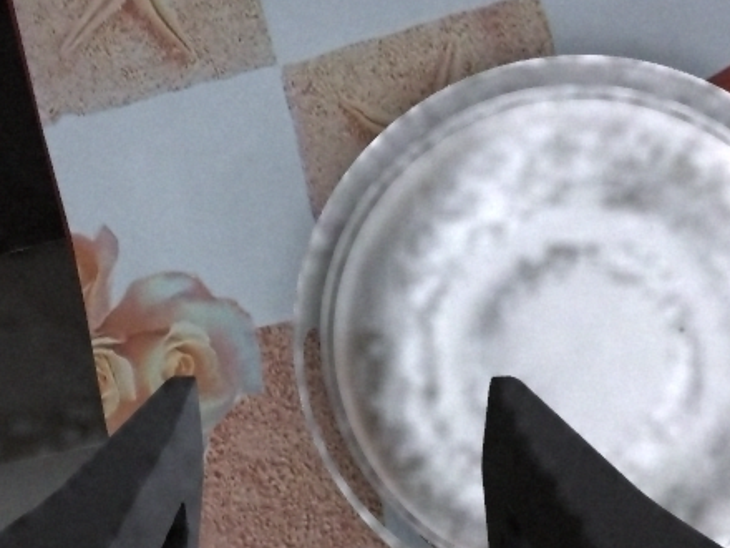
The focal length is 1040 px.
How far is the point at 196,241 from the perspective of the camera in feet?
0.88

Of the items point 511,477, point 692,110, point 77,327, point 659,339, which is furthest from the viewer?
point 77,327

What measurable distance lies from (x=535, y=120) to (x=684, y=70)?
0.05m

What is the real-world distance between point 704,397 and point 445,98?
0.317 feet

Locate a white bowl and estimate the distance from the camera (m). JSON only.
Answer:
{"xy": [679, 362], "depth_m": 0.211}

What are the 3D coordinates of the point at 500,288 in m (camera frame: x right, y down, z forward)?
(0.027, 0.003, 0.214)

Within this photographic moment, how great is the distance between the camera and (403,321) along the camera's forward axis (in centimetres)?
21.9

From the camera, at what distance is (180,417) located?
105 mm

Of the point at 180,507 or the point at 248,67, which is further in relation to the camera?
the point at 248,67

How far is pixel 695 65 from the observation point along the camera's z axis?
0.838 feet

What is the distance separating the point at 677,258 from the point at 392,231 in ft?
0.19

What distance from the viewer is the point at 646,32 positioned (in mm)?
257

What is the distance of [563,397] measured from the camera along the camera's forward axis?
214mm

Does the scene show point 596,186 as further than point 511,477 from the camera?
Yes

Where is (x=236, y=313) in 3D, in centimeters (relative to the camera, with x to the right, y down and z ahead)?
(-3.3, 1.0, 26.8)

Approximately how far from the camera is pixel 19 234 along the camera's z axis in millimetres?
653

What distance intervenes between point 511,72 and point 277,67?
0.194ft

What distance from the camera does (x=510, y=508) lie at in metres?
0.11
